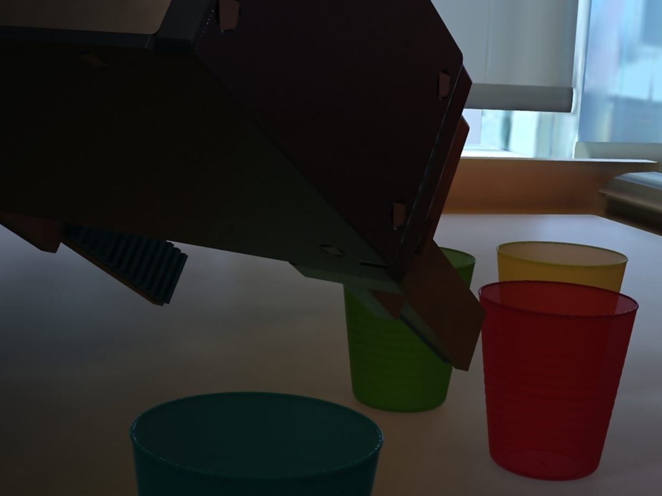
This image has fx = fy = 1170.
real distance the spot at pixel column 22, row 321 to the red plastic cup seen at column 561, row 329	409mm.
range the spot at pixel column 435, row 296 to the spot at pixel column 656, row 394	457mm.
the spot at pixel column 406, row 166 depth estimate	197mm.
the red plastic cup seen at column 561, row 329 range from camera	517mm.
deeper object, the spot at pixel column 22, row 321 vs the spot at pixel column 470, row 331	The spot at pixel column 22, row 321.
farther of the spot at pixel column 435, row 296 and the spot at pixel column 656, row 394	The spot at pixel column 656, row 394.
Distance (the spot at pixel column 406, row 166, the spot at pixel column 30, row 212)	90mm.
the spot at pixel column 30, row 212 depth value	246mm.
